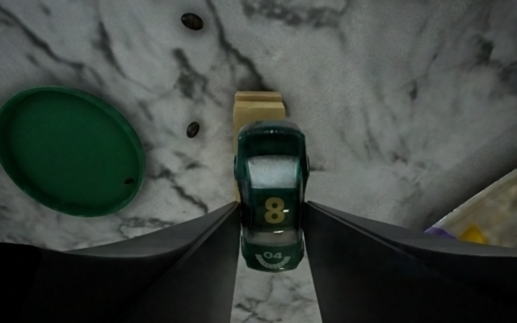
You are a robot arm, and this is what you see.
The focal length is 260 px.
**Question:** Tell me the sideways distance I'd have to cover to line up with the green lid.
**Answer:** To line the gripper up with the green lid, it needs to move 12 centimetres left.

**Question:** Tell me the sideways distance I'd have to cover to line up with the coffee bean at pixel column 191, row 20.
**Answer:** To line the gripper up with the coffee bean at pixel column 191, row 20, it needs to move 4 centimetres left.

**Question:** tcp to the coffee bean at pixel column 191, row 20 along the approach axis, how far
**Answer:** In the gripper's forward direction, the gap from the tips to the coffee bean at pixel column 191, row 20 measures 8 centimetres.

**Question:** Distance from the jaw tips to the tan wooden block at pixel column 238, row 96 along the approach axis?
**Answer:** Measured along the approach axis, the fingertips are short of the tan wooden block at pixel column 238, row 96 by 6 centimetres.

